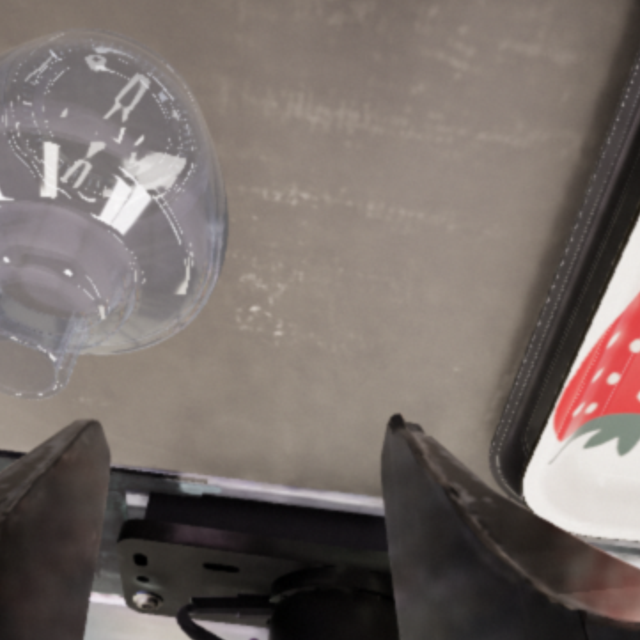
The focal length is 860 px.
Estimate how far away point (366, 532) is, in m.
0.38
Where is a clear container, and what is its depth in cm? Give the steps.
Location: (52, 142)
Opposite edges: (1, 53), (137, 350)
Span in the image = √((137 − 1)² + (350 − 53)²) = 327 px
Physical span ≈ 7.2 cm
Distance = focal length × physical span / span in the image = 860 × 7.2 / 327 = 18.9 cm
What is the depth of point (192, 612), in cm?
37.0
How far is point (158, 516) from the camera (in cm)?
37.1
